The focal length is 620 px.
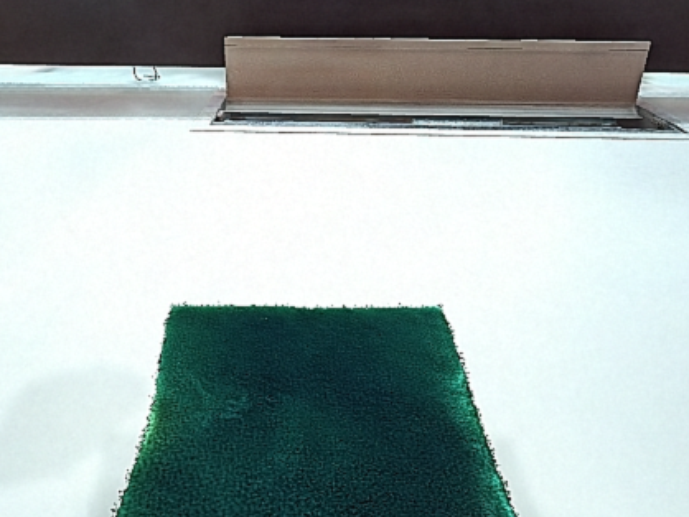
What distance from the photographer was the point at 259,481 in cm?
10.4

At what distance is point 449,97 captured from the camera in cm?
57.4

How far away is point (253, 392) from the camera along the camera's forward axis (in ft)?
0.407

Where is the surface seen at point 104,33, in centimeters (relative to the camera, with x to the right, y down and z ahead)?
(-22.6, -21.0, 56.8)

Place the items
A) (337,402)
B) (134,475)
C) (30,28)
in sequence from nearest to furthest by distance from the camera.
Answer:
(134,475) → (337,402) → (30,28)

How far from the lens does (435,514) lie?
0.101 meters

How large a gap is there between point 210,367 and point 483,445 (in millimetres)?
58

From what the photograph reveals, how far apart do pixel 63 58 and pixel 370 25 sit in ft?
0.959

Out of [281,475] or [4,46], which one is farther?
[4,46]

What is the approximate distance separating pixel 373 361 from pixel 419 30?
506 mm

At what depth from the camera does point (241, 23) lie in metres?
0.571

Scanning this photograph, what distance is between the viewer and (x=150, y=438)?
0.111 meters

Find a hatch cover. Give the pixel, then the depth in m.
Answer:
(520, 84), 0.573 m

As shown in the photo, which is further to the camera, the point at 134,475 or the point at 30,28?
the point at 30,28

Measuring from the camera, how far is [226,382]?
0.415 ft

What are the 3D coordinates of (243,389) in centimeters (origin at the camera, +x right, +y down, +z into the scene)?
(-2.1, 2.7, 12.5)

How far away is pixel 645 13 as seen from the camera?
0.587m

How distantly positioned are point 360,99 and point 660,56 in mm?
283
